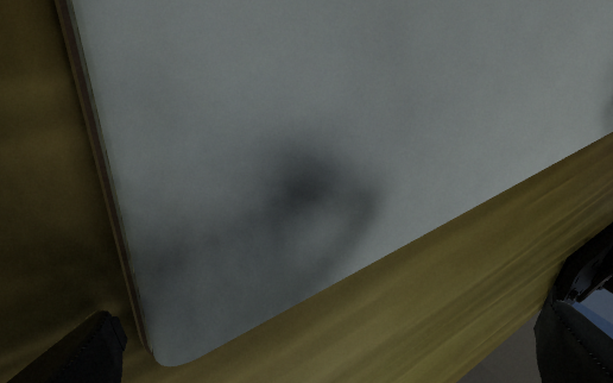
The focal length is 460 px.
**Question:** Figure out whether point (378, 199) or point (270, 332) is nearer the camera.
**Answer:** Point (378, 199).

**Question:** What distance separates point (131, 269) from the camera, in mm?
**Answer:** 105 mm.

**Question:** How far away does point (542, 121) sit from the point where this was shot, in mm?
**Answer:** 189 mm.

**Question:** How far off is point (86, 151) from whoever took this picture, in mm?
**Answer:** 94 mm.

